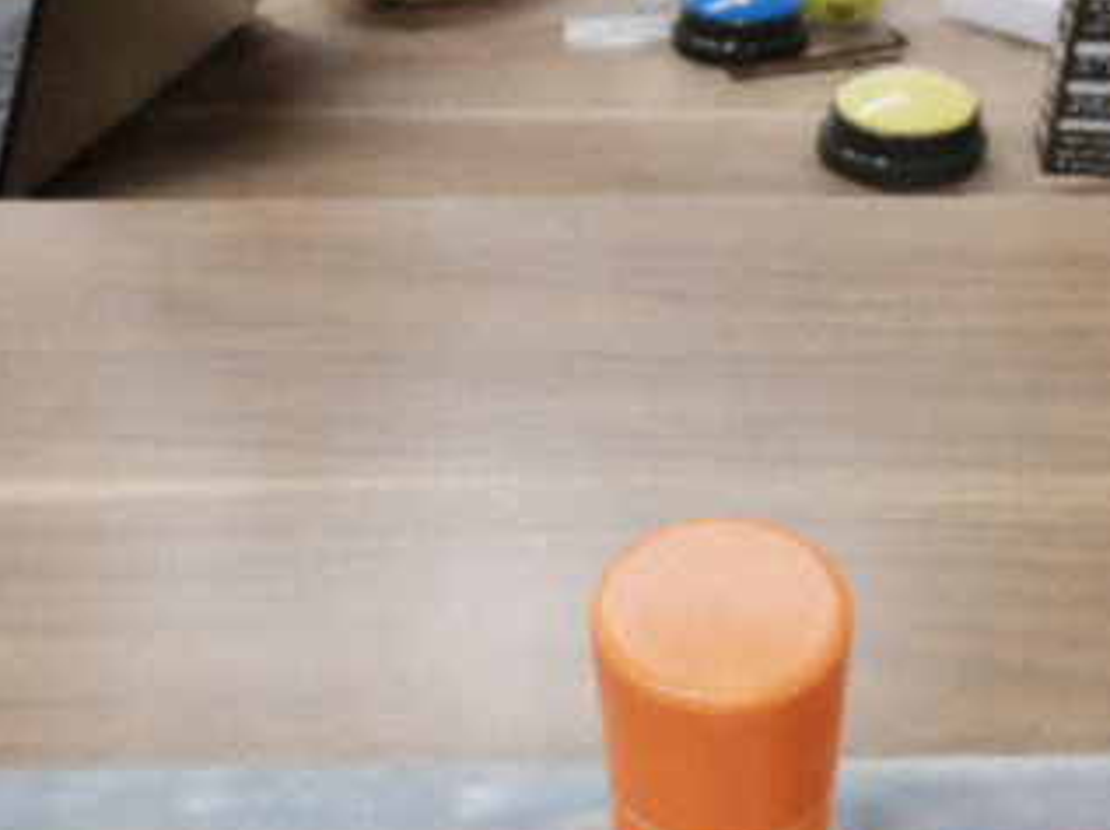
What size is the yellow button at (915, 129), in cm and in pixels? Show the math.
Actual size ≈ 8.2 cm
Endpoints: (819, 129), (983, 129)
Apparent size = 983 − 819 = 164 px
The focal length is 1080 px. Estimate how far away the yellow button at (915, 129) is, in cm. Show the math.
Depth = focal length × actual size / apparent size = 1080 × 8.2 / 164 = 54.0 cm
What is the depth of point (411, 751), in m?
0.22
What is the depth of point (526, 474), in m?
0.29
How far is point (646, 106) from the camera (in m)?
0.61
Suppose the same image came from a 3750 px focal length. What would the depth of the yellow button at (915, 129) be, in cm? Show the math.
Depth = focal length × actual size / apparent size = 3750 × 8.2 / 164 = 187.5 cm
